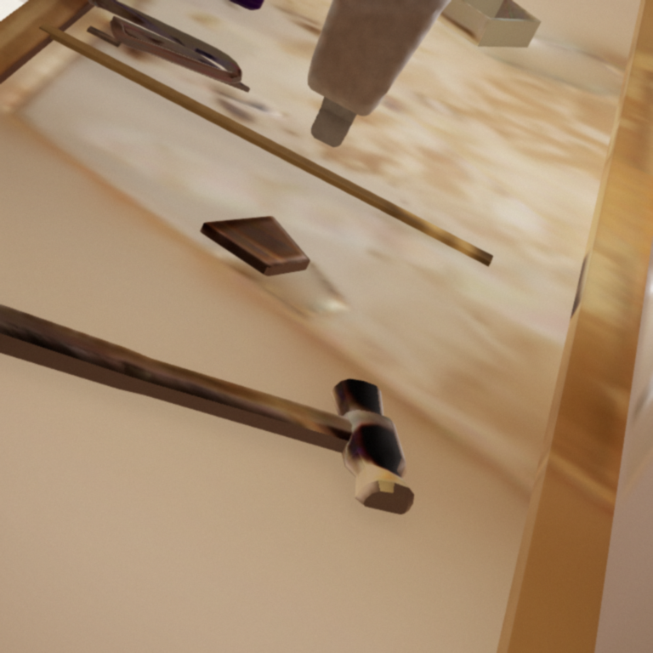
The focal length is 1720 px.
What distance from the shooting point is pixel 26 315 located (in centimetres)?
70.3

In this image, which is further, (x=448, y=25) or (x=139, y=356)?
(x=448, y=25)

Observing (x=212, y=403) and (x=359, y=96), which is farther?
(x=359, y=96)

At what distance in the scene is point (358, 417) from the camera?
0.74 m

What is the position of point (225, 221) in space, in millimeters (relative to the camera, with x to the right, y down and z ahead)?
(-50, -52, 851)

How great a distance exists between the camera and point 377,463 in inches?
28.55

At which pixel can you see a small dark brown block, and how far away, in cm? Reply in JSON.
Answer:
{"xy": [249, 241], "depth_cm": 84.4}

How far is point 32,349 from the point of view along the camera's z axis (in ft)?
2.28

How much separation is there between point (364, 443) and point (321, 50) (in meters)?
0.20

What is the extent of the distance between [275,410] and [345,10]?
0.20 m

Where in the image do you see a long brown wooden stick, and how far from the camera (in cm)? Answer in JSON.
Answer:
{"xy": [266, 145], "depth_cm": 94.4}

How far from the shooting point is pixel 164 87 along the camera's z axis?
0.95 meters

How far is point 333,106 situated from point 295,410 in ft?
0.70

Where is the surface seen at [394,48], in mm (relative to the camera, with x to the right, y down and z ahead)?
(32, -130, 805)

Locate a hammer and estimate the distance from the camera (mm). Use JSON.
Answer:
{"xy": [351, 431], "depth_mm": 738}

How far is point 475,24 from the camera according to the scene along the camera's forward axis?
47.79 inches

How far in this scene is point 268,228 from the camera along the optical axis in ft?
2.83

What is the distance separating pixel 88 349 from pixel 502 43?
617 millimetres

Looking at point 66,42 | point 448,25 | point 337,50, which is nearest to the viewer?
point 337,50

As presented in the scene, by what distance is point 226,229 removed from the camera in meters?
0.84
